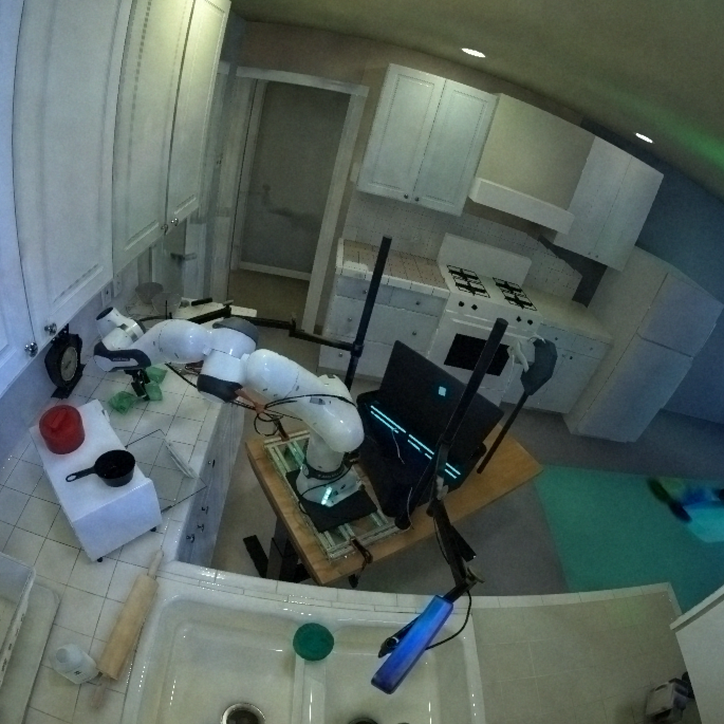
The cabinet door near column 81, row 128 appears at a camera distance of 65.9 cm.
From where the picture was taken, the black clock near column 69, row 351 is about 119.8 cm away.
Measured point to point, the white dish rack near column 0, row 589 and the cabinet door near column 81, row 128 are 106.7 cm apart.
